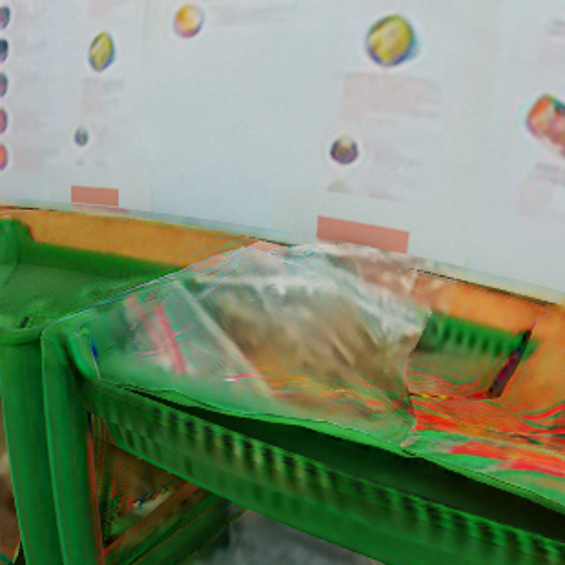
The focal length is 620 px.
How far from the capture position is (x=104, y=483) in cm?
43.6

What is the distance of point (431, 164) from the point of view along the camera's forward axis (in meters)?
0.311

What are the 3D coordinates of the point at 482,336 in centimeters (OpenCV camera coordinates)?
(10.3, 2.6, 30.9)

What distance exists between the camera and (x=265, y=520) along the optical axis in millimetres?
318

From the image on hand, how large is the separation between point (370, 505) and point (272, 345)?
11.7 cm

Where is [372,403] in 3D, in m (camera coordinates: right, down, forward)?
(0.033, 0.045, 0.224)

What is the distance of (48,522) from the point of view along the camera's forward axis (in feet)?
0.825

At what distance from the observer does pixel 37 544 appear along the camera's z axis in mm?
249

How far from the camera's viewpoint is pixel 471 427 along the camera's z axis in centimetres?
25.2

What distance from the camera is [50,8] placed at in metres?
0.447

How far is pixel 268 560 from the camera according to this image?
0.295m

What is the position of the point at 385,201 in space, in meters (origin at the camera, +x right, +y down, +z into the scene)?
(0.054, -0.045, 0.330)

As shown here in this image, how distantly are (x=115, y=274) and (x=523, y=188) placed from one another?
0.278 m

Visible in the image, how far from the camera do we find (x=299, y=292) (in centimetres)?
27.6
